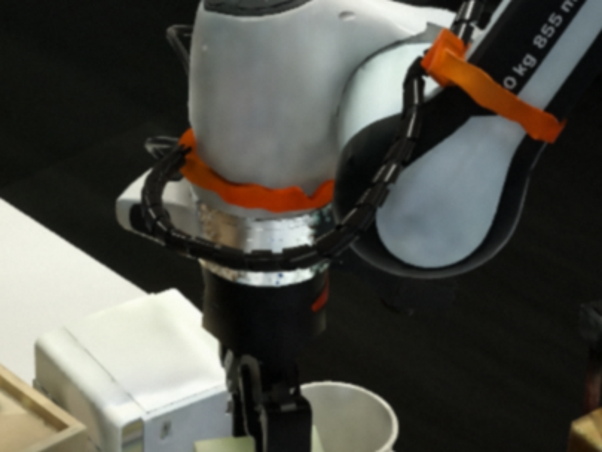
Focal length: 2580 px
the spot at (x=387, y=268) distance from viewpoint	5 ft.
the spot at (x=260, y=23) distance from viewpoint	5 ft.
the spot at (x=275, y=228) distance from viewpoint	5 ft.
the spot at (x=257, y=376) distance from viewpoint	5 ft.
